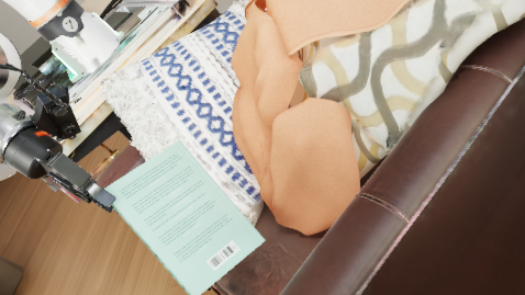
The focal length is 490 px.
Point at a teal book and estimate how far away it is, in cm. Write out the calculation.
Pixel: (224, 237)
Edges: (139, 165), (229, 270)
Size in pixels = sqrt((229 - 139)**2 + (270 - 165)**2) = 138 px
True size ~ 23.6 cm
Distance = focal length * true size / size in pixels = 490 * 23.6 / 138 = 83.8 cm
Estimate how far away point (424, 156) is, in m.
0.678
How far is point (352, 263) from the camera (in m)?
0.623
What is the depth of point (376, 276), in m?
0.626
